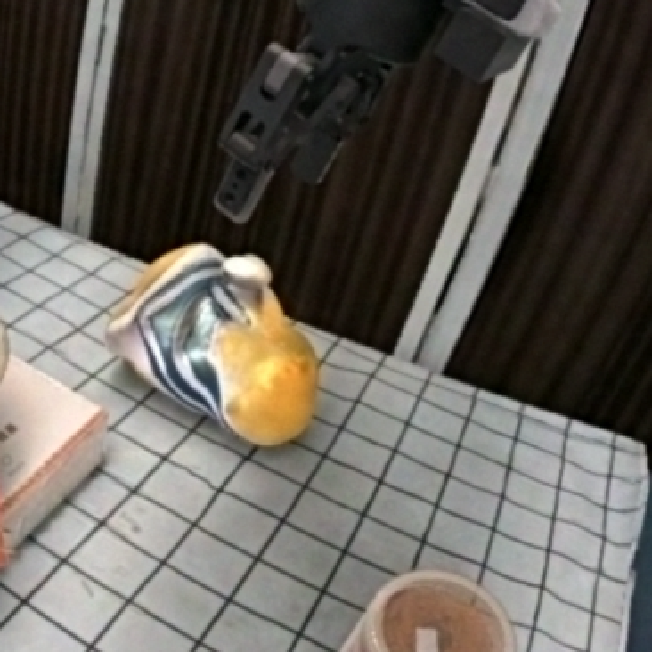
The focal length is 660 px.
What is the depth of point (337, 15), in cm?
30.6
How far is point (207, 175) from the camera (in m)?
0.74
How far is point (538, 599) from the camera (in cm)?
38.5
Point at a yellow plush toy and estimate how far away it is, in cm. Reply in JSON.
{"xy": [205, 353], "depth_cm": 44.5}
